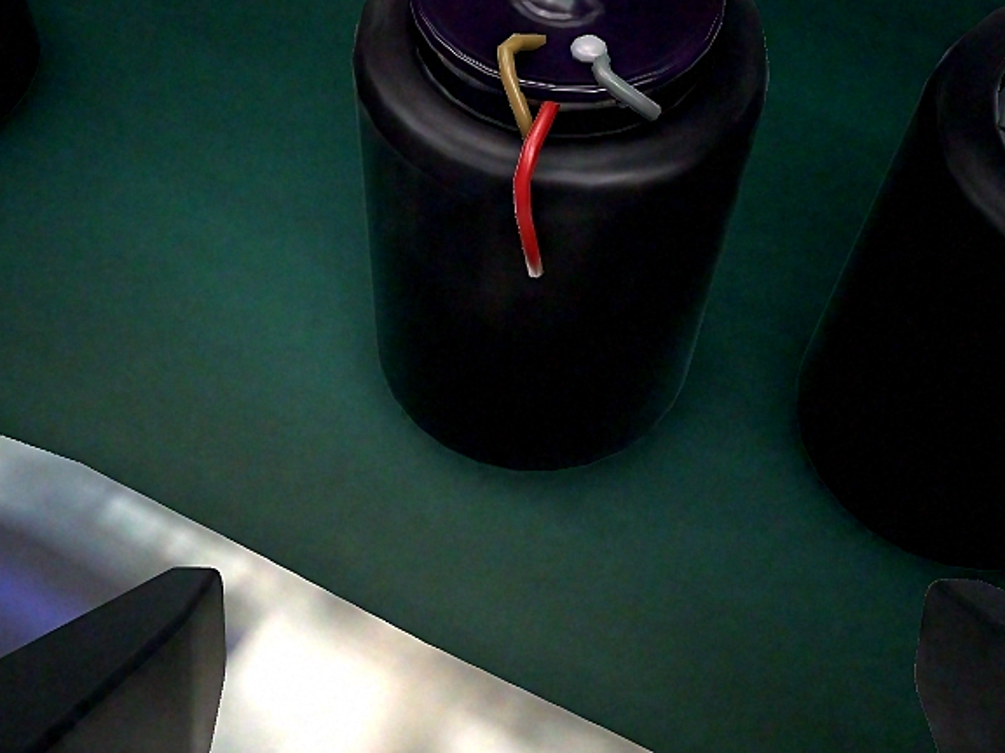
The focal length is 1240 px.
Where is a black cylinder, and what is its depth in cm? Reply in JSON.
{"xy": [477, 304], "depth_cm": 19.5}
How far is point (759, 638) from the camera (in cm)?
22.3
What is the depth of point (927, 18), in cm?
31.0
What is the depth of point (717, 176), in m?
0.18
